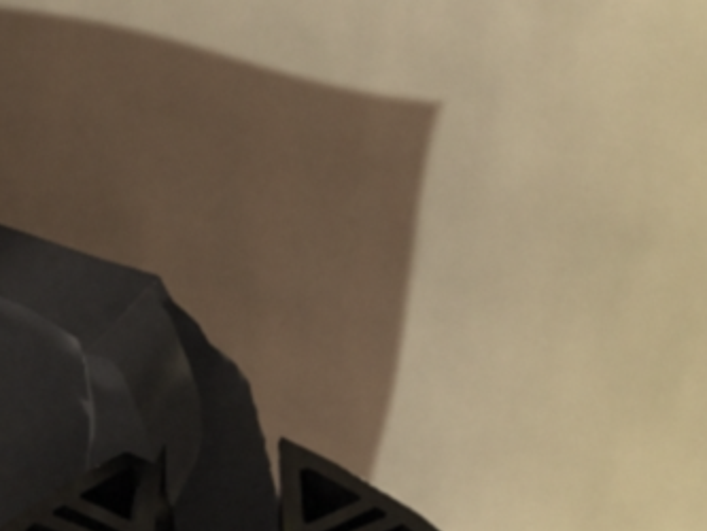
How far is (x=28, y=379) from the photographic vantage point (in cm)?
12.5

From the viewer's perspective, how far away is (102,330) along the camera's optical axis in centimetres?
12.0

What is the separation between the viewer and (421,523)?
11.6cm

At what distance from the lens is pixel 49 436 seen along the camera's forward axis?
12.8cm

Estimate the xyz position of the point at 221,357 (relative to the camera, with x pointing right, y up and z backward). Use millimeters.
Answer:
(-11, -8, -132)

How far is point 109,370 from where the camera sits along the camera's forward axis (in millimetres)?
116

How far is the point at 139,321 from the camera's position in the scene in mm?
119

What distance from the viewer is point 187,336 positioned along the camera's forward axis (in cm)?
13.0

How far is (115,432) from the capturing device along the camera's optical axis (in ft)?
0.391

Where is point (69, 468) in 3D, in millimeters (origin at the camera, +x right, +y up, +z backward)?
(-24, -17, -129)

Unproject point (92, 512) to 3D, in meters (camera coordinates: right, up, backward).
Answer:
(-0.019, -0.018, -0.115)

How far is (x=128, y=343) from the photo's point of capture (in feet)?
0.385
